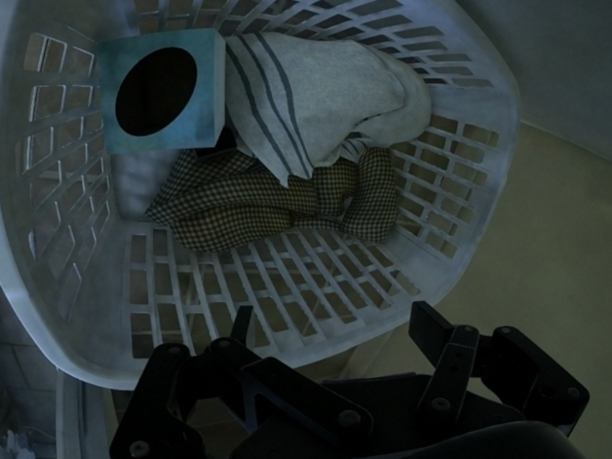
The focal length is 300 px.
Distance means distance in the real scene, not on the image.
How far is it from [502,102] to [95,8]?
1.609 feet

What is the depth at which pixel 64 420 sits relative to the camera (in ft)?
0.832

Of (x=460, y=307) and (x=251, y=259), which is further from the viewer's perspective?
(x=460, y=307)

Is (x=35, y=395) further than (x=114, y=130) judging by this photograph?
Yes

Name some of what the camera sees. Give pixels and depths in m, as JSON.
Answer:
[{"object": "teal tissue box", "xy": [167, 97], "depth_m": 0.338}, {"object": "brown checkered towel", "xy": [251, 211], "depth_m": 0.435}, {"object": "white towel", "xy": [320, 101], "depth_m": 0.343}]

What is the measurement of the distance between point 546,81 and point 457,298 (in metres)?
0.549

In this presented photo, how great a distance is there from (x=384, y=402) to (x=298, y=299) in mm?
340

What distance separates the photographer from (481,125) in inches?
15.38

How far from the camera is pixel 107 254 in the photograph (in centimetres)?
31.9

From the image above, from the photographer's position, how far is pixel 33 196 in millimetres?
303

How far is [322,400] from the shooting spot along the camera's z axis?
69 millimetres

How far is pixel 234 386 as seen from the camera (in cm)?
10.0

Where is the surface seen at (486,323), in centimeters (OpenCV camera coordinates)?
(43.6, 22.1, 60.7)

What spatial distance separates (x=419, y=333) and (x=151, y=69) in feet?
1.328

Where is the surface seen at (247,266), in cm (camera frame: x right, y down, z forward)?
(-11.1, 7.1, 55.9)

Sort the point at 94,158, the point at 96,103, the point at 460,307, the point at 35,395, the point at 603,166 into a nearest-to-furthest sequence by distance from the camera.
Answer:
the point at 94,158, the point at 96,103, the point at 603,166, the point at 460,307, the point at 35,395

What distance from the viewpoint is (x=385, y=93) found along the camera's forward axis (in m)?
0.372

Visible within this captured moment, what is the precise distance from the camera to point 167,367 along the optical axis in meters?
0.083
